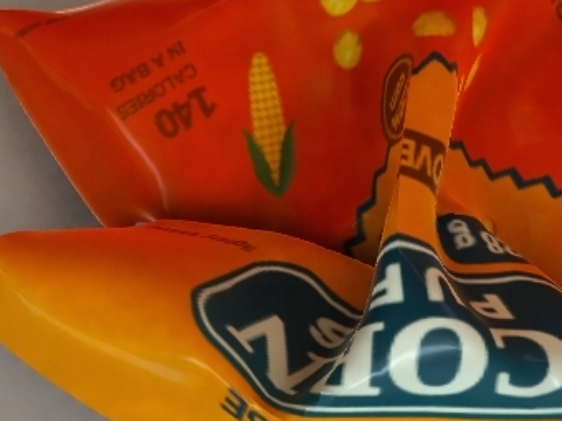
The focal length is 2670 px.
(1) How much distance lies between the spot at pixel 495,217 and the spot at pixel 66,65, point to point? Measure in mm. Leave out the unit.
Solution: 66
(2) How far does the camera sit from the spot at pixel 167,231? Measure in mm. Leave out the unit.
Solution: 369
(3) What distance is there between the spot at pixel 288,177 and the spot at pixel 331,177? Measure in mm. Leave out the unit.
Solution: 7
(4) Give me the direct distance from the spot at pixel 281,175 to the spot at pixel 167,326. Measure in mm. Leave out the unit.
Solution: 41
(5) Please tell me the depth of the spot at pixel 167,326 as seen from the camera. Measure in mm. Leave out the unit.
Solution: 345
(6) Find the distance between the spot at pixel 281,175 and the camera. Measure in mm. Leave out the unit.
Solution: 377
